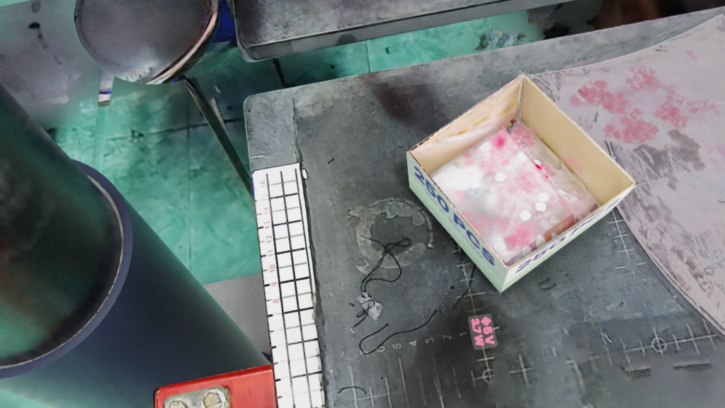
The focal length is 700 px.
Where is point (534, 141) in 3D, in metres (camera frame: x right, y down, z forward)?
(0.115, -0.042, 0.468)

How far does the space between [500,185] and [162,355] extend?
344 millimetres

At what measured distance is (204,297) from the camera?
2.369 ft

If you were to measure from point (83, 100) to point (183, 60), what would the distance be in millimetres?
613

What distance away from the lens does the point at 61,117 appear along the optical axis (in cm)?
153.2

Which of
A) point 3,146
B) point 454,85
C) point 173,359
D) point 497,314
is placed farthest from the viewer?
point 173,359

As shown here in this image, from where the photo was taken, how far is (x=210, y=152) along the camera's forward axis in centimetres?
146.4

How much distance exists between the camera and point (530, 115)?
456 millimetres

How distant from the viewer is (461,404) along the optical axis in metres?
0.403

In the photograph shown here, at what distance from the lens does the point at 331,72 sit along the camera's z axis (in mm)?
1526

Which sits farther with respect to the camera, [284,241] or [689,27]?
[689,27]

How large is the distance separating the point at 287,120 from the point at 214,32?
0.622 meters

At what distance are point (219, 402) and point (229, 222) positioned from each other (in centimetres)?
98.4

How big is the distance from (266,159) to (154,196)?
1014mm

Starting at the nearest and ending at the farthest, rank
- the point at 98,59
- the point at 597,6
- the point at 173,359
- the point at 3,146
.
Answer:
the point at 3,146 → the point at 173,359 → the point at 98,59 → the point at 597,6

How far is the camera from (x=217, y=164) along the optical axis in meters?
1.451

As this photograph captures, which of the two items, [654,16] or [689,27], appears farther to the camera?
[654,16]

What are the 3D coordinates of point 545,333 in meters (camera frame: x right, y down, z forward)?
(0.108, 0.076, 0.416)

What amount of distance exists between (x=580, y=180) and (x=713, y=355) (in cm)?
12.7

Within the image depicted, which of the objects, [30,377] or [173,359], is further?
[173,359]

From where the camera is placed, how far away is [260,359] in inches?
38.06

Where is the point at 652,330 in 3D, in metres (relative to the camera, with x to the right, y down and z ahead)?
(0.170, 0.074, 0.412)

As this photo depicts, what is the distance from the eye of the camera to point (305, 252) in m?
0.450
